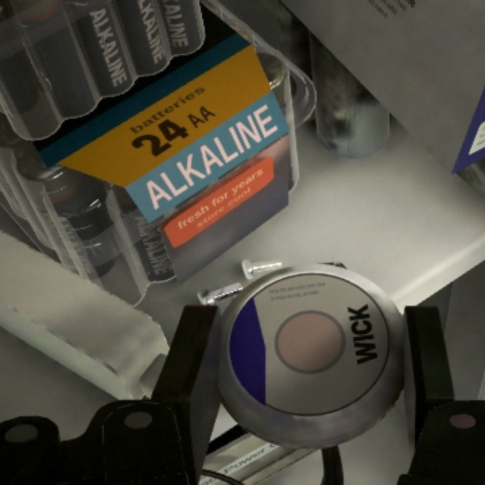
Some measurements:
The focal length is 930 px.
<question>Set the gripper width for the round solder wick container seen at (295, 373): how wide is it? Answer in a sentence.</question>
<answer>A gripper closing on the round solder wick container seen at (295, 373) needs an opening of about 40 mm.</answer>
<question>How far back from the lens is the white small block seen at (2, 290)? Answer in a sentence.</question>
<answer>Relative to the camera, the white small block seen at (2, 290) sits at a depth of 235 mm.</answer>
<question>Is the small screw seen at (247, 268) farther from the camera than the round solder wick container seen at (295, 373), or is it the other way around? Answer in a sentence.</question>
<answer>Between the round solder wick container seen at (295, 373) and the small screw seen at (247, 268), the one that lies farther from the camera is the small screw.</answer>
